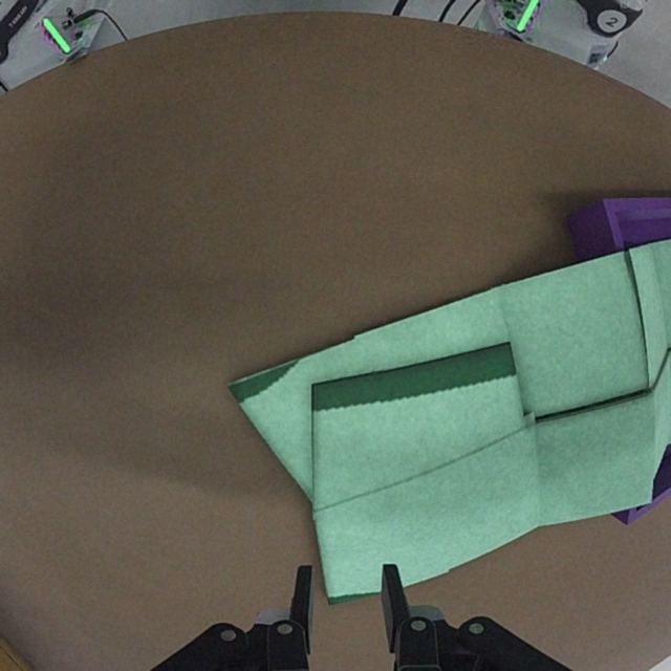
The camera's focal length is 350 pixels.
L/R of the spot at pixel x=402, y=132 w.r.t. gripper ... right
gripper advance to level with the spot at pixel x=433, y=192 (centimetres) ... 5.7
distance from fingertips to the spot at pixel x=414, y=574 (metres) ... 0.076
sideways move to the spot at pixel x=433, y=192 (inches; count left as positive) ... -2.0
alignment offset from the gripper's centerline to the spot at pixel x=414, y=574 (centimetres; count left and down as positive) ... [-4.4, 3.9]
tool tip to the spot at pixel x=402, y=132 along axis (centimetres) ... 5.6
